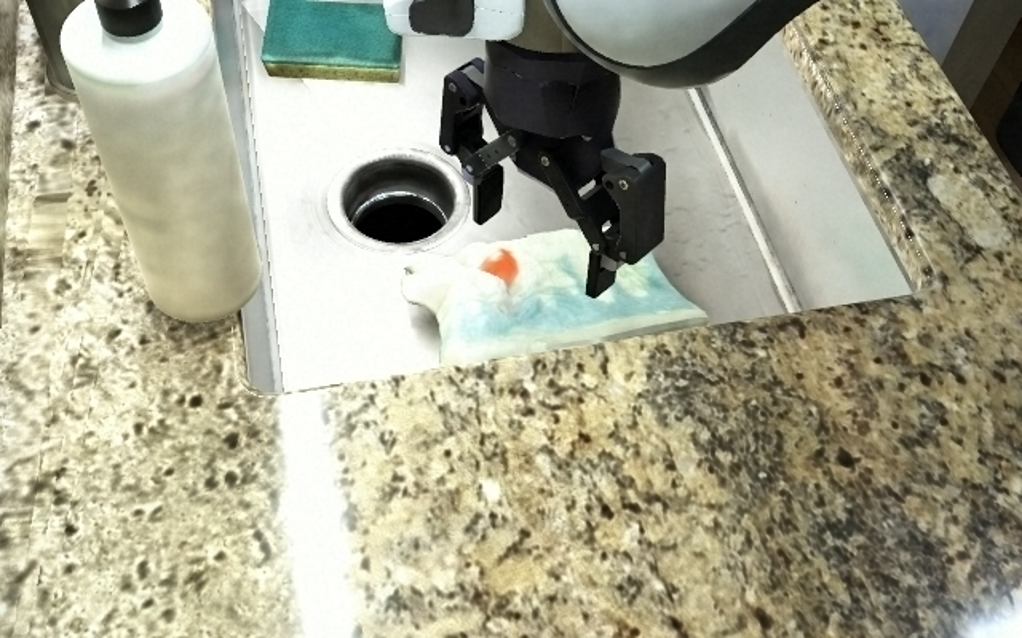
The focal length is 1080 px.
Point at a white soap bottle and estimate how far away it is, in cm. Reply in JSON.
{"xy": [154, 150], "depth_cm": 46.8}
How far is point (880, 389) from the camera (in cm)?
57.8
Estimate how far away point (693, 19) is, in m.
0.36
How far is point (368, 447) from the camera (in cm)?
54.0
